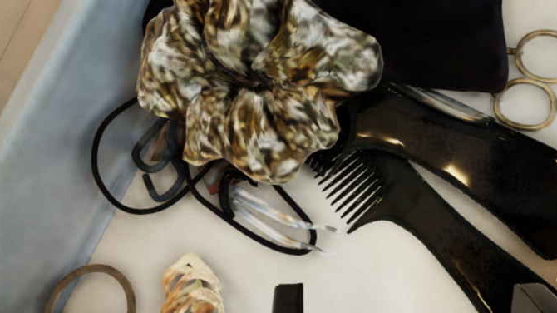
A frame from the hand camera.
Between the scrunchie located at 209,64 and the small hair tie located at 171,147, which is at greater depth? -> the small hair tie
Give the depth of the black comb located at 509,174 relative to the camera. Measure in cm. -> 27.0 cm
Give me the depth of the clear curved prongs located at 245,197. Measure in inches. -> 12.5 in
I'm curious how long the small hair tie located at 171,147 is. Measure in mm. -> 43 mm
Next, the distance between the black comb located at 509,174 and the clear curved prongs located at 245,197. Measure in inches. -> 5.1 in
